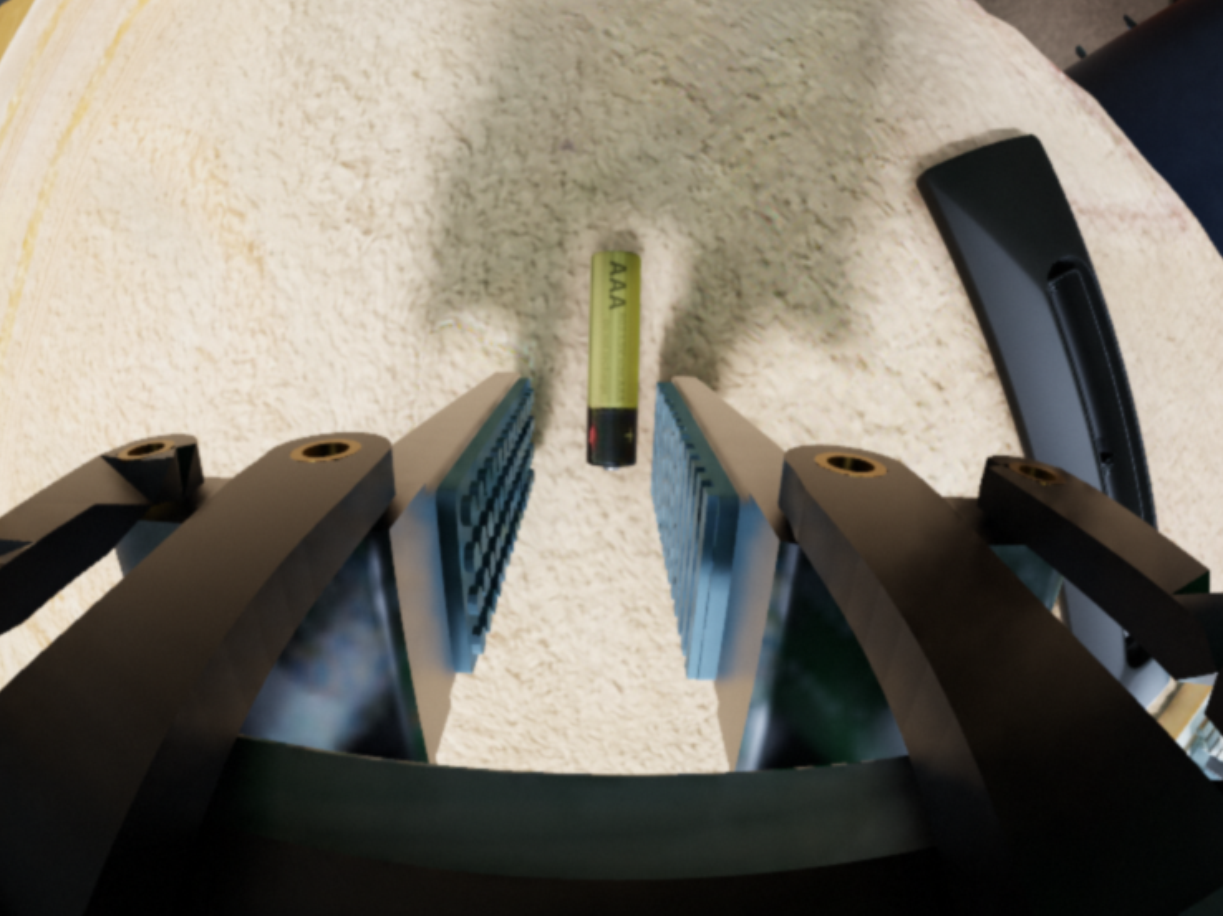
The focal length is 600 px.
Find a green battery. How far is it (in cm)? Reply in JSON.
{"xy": [622, 265], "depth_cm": 11.0}
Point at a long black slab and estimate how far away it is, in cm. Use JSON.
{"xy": [1069, 423], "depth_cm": 11.3}
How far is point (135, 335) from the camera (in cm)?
11.9
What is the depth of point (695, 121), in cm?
11.6
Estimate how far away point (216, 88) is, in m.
0.109
